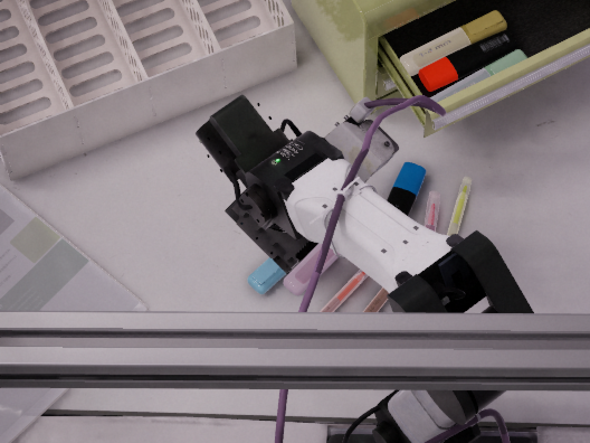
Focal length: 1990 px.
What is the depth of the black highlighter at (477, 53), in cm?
213.9
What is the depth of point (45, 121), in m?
2.004
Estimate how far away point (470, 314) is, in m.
0.975
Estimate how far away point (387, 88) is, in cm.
205.0
